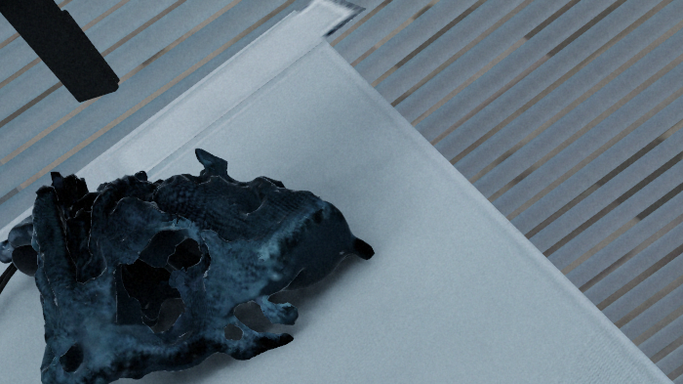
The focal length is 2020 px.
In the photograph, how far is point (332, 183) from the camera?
115.5 cm

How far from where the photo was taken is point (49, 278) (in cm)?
103.5

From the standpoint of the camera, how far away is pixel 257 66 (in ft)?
4.41

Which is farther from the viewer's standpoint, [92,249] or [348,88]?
[348,88]

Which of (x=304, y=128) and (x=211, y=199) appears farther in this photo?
(x=304, y=128)

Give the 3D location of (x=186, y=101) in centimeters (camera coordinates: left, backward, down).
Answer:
(10.4, -136.5, -6.1)

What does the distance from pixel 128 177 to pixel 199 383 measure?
11.5 cm

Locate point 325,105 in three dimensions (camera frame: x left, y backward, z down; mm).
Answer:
(10, -1241, -53)

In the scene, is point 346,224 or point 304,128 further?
point 304,128

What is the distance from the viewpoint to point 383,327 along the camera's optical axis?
3.289 feet

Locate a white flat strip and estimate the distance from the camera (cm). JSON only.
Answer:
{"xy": [207, 108], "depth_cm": 133.5}

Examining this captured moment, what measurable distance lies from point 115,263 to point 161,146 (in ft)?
0.99

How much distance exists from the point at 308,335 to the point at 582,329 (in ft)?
0.59

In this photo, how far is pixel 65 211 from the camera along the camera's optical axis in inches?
43.20

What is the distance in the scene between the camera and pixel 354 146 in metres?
1.18

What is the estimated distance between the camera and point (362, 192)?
1.12m

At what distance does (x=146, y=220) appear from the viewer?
1039 mm

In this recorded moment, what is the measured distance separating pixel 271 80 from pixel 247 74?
32 mm
